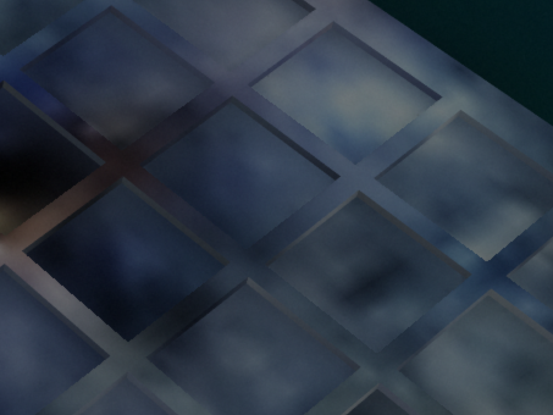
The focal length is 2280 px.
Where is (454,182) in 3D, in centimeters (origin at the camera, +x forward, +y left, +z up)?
(65.0, -5.1, 0.7)

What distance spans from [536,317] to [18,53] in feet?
0.537

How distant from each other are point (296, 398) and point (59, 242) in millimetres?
77

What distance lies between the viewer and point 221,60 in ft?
2.178

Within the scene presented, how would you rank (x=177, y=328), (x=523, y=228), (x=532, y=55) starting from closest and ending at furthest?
(x=177, y=328), (x=523, y=228), (x=532, y=55)

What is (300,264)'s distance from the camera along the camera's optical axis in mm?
622

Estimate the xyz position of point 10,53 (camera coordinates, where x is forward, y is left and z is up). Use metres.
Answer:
(0.647, 0.075, 0.044)

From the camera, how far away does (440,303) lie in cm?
61.8

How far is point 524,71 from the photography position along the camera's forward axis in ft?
2.494

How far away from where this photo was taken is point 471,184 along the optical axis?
0.651 m

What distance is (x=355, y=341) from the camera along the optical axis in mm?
605

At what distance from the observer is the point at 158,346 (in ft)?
1.945

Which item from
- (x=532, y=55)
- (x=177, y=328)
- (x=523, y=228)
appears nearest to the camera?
(x=177, y=328)

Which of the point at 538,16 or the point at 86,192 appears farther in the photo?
the point at 538,16

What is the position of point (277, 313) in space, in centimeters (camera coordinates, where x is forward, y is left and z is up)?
(61.0, 0.0, -2.8)

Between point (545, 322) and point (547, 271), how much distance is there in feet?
0.068

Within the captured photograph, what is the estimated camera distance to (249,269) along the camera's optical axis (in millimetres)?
614

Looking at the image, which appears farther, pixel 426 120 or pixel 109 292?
pixel 426 120

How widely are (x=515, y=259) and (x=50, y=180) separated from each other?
13.0 cm

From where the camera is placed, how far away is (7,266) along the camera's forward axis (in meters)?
0.600

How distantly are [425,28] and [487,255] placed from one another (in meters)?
0.148

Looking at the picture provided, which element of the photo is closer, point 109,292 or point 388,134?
point 109,292

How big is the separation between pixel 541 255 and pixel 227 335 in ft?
0.316
